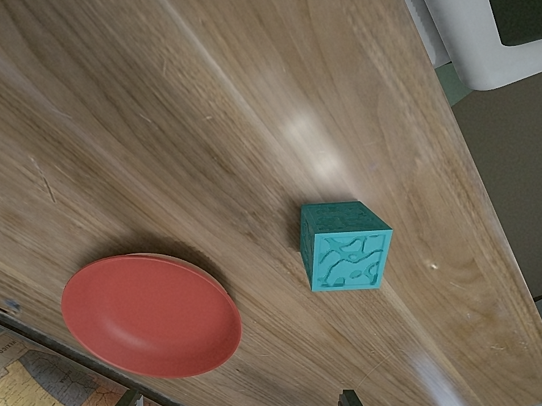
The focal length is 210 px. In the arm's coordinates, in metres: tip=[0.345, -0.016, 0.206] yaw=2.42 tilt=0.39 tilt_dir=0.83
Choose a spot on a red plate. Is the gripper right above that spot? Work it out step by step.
Red plate: pixel (116, 321)
Going straight down, the gripper lands at: (250, 254)
Offset right in the image: about -0.153 m
Offset up in the image: about -0.087 m
Image right, in the arm's axes = (cos(yaw), sin(yaw)) = (cos(2.42), sin(2.42)) = (-0.751, 0.661)
Image up, in the arm's axes = (-sin(yaw), cos(yaw)) = (-0.661, -0.751)
Move = offset right * image right + offset up * image up = -0.153 * (-0.751, 0.661) + (-0.087) * (-0.661, -0.751) = (0.172, -0.036) m
Goal = tip + move = (0.345, -0.016) + (0.172, -0.036) = (0.517, -0.052) m
Distance to move = sqrt(0.172^2 + (-0.036)^2) = 0.176 m
Lined up (within 0.02 m)? 0.176 >= 0.02, so no
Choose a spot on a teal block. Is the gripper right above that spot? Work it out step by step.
Teal block: pixel (346, 228)
Going straight down, the gripper lands at: (250, 254)
Offset right in the image: about 0.068 m
Offset up in the image: about 0.053 m
Image right, in the arm's axes = (cos(yaw), sin(yaw)) = (cos(2.42), sin(2.42)) = (-0.751, 0.661)
Image up, in the arm's axes = (-sin(yaw), cos(yaw)) = (-0.661, -0.751)
Move = offset right * image right + offset up * image up = 0.068 * (-0.751, 0.661) + 0.053 * (-0.661, -0.751) = (-0.086, 0.005) m
Goal = tip + move = (0.345, -0.016) + (-0.086, 0.005) = (0.259, -0.011) m
Distance to move = sqrt((-0.086)^2 + 0.005^2) = 0.086 m
Lined up (within 0.02 m)? 0.086 >= 0.02, so no
